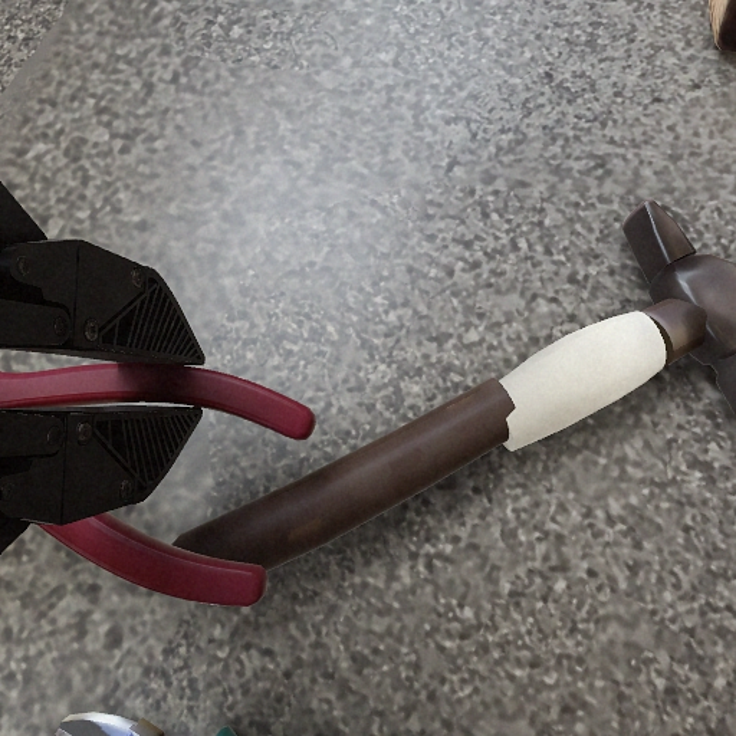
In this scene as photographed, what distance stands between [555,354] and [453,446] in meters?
0.050

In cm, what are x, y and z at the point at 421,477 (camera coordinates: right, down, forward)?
(1.9, 3.9, 20.3)

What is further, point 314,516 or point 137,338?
point 314,516

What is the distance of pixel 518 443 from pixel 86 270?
0.148m

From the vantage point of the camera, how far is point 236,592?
0.566 feet

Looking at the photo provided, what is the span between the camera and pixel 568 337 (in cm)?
21.2

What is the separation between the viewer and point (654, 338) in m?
0.207

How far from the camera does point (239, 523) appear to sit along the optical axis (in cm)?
20.0

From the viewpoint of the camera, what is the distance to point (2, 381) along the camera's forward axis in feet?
0.626

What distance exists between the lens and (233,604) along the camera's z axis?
0.172 meters

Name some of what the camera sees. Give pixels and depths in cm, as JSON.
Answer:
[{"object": "red handled pliers", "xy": [243, 391], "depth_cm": 18.7}, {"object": "small hammer", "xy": [557, 393], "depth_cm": 20.2}]

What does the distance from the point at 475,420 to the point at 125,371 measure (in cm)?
11.9

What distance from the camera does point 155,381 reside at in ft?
0.620

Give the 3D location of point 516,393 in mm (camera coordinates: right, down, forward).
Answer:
(53, 9, 205)

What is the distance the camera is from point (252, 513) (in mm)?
201

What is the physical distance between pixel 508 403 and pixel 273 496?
89 mm

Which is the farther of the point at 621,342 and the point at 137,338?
the point at 621,342
